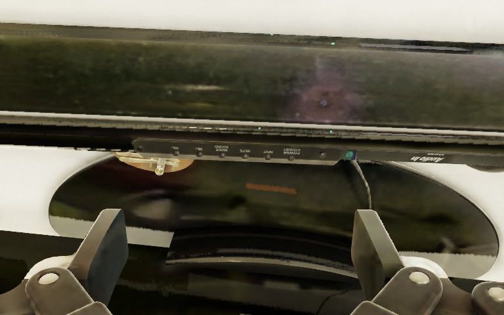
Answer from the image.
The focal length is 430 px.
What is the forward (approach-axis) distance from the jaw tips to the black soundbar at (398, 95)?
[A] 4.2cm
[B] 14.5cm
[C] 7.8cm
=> [C] 7.8cm
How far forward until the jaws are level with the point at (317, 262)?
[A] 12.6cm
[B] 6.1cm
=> [A] 12.6cm
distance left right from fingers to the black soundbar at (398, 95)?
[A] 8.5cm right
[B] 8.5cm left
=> [A] 8.5cm right
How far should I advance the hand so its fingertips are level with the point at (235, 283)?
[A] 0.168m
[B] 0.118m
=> [B] 0.118m
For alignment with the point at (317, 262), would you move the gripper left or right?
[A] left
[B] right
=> [B] right
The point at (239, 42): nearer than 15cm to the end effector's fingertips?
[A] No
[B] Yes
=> [B] Yes
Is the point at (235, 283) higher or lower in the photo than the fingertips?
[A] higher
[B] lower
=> [B] lower
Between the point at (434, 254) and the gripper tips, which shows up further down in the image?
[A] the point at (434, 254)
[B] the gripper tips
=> [A] the point at (434, 254)
